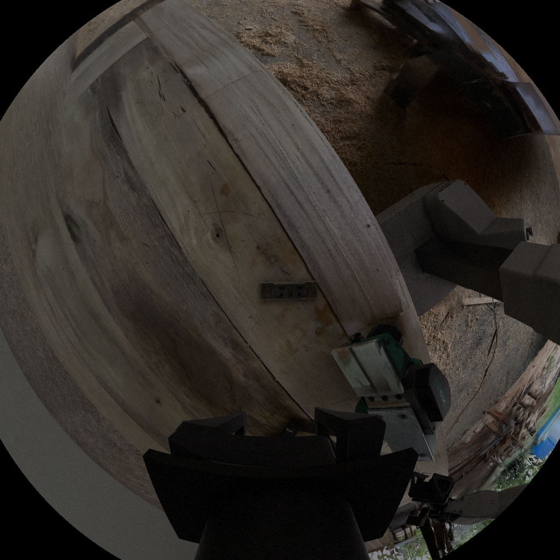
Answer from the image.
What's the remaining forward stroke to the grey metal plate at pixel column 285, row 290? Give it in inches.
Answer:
6.4
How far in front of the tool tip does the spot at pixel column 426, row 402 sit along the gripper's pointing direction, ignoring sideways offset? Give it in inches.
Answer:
2.5
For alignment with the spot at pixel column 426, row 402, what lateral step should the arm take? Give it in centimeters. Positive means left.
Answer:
-18.8
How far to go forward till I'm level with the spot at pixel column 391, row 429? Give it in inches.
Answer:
4.6
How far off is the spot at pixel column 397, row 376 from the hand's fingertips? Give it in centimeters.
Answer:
16.3
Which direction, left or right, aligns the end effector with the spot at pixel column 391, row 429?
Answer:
right
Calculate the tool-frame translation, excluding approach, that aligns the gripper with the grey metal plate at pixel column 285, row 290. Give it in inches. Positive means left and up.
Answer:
[-0.3, 4.3]
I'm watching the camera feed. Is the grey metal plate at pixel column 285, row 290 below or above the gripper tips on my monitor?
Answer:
above
